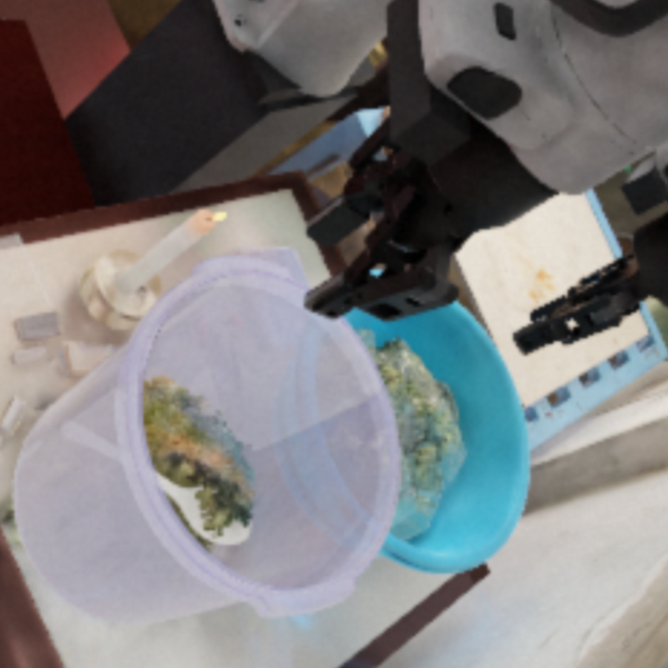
> For a two-finger grasp, how wide is the lavender plastic bucket at (305, 379) in cm?
24.4
> How far off is the lavender plastic bucket at (305, 379) from the candle holder at (121, 288) in cm?
15.4
> Depth to the lavender plastic bucket at (305, 379), please. Measure in cm.
68.5
> Guess how far the candle holder is from the lens. Measure in cm.
72.1
